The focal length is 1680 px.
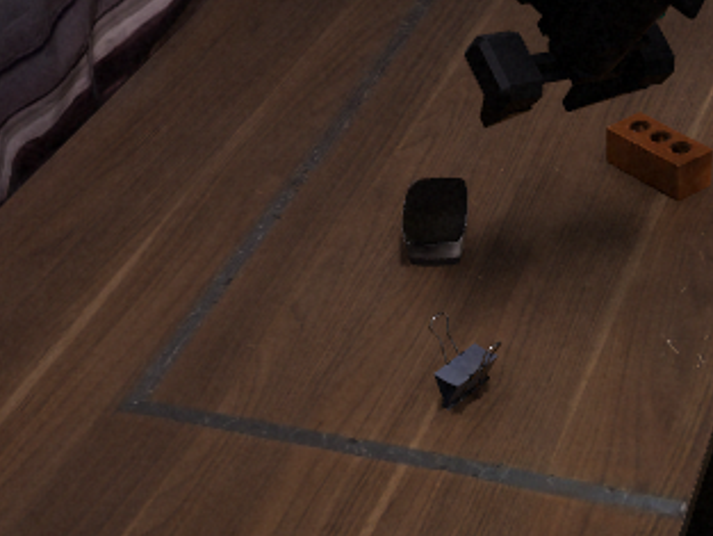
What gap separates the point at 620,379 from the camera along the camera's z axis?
53.43 inches

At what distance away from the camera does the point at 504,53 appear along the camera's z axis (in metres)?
1.316

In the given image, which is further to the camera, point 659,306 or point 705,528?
point 705,528

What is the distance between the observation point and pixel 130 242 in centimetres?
159.6

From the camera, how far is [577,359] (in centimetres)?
138.5

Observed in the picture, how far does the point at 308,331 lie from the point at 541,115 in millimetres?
420

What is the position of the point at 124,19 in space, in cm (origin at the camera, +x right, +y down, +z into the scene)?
(-25.8, -27.6, 189.5)

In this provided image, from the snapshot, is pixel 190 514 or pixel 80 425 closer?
pixel 190 514

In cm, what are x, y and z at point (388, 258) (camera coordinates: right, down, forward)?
(2.9, -0.8, 153.5)

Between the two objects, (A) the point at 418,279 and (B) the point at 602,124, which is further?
(B) the point at 602,124

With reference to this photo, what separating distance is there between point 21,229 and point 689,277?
637mm

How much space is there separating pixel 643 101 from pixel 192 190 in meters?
0.473

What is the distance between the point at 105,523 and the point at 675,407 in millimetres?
452

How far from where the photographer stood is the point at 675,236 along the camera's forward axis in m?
1.524

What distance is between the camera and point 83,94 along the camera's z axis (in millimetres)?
1819

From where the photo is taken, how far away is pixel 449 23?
1.925 metres

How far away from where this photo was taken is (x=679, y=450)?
4.193ft
